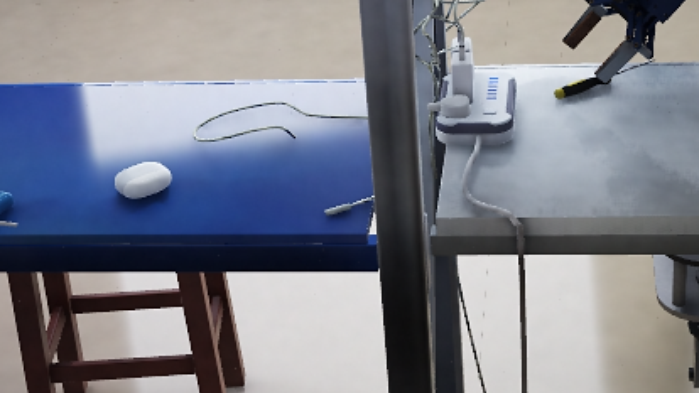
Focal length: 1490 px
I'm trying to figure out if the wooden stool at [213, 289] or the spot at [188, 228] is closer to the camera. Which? The spot at [188, 228]
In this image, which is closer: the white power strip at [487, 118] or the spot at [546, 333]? The white power strip at [487, 118]
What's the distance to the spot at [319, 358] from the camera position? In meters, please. 2.65 m
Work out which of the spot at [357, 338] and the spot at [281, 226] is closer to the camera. The spot at [281, 226]
